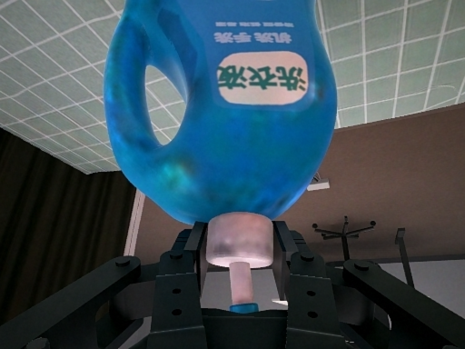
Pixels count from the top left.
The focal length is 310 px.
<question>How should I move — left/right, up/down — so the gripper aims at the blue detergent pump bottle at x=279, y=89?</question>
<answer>0.7 inches to the right and 2.9 inches up.</answer>
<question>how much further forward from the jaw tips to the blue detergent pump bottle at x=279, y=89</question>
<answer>Approximately 0.3 inches.</answer>
